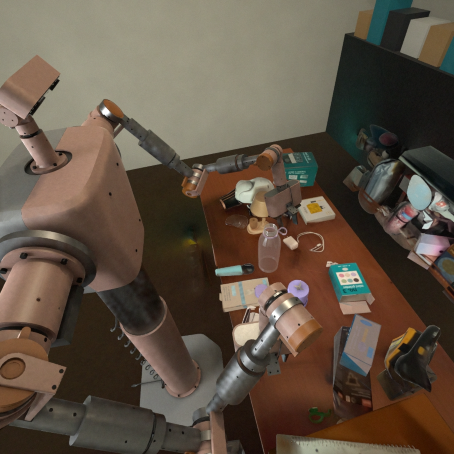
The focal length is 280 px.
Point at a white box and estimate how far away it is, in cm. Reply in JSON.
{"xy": [310, 209], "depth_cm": 123.9}
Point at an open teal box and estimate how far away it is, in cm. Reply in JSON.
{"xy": [349, 287], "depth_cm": 93.9}
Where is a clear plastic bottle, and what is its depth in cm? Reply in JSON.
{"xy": [268, 235], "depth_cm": 92.5}
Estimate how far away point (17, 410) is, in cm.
33.7
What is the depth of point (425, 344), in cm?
64.4
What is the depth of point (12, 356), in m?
0.33
